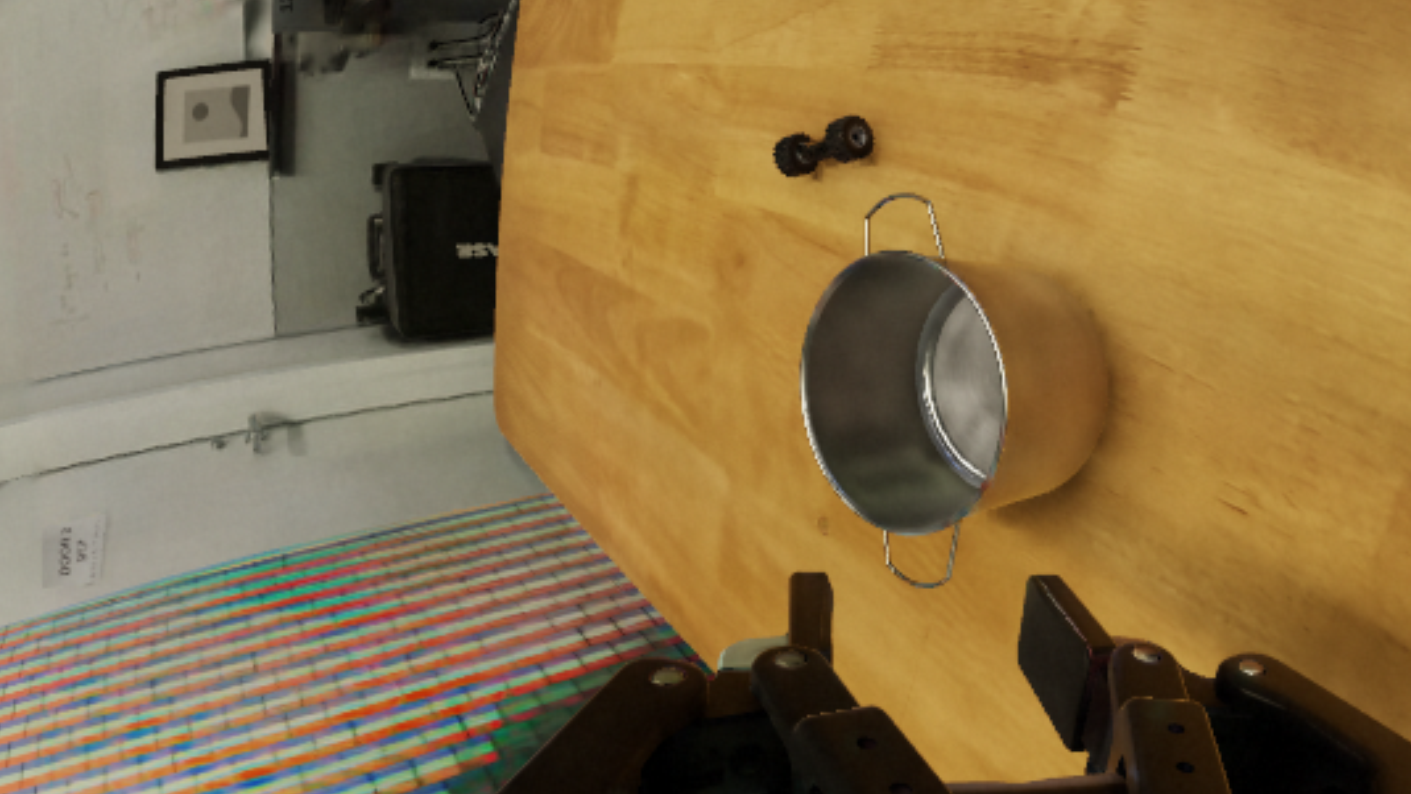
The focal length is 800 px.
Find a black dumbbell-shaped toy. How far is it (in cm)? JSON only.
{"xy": [837, 143], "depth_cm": 31.8}
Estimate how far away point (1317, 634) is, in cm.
21.9
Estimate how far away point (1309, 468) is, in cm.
21.3
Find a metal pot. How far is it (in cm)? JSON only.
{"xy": [937, 349], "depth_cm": 32.3}
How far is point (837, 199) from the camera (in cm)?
35.4
